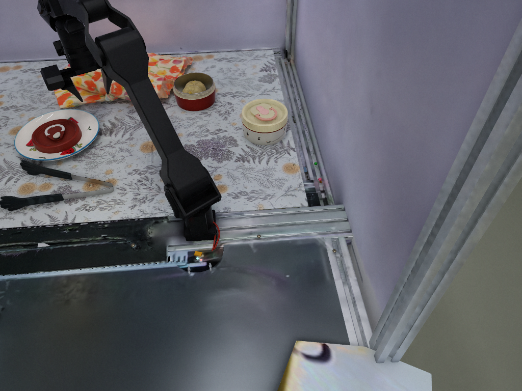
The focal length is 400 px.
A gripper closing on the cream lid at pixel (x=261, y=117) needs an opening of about 11.4 centimetres.
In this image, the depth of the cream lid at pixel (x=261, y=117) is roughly 100.9 centimetres.
